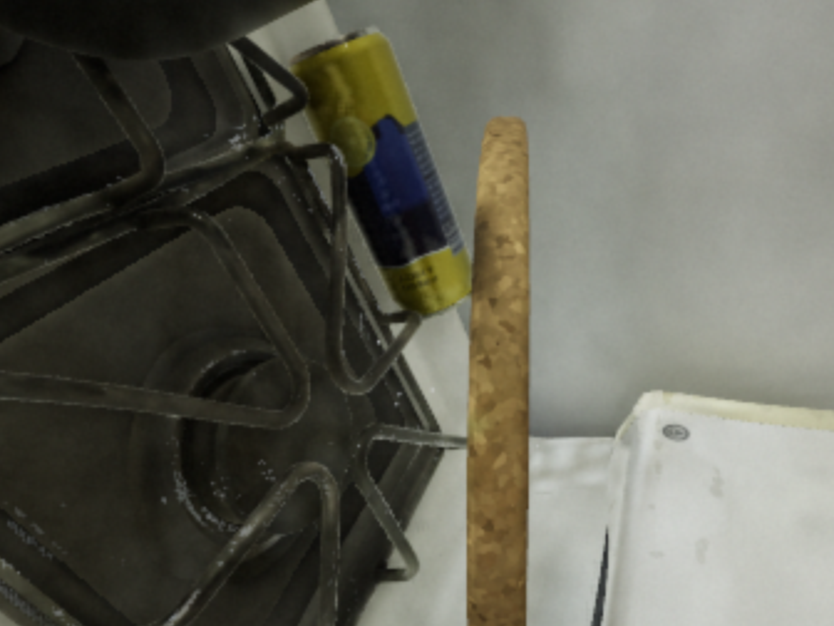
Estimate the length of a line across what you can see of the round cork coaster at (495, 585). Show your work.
Physical size: about 1.0 cm
Edges: (466, 440), (528, 441)
Apparent size = sqrt((528 - 466)^2 + (441 - 440)^2) = 62 px
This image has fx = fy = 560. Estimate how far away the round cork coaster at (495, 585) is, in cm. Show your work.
Depth = focal length * physical size / apparent size = 560 * 1.0 / 62 = 9.0 cm
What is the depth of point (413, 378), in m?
0.365
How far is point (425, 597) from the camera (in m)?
0.351
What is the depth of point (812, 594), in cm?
27.8
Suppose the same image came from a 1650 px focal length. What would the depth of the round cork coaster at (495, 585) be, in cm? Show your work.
Depth = focal length * physical size / apparent size = 1650 * 1.0 / 62 = 26.6 cm
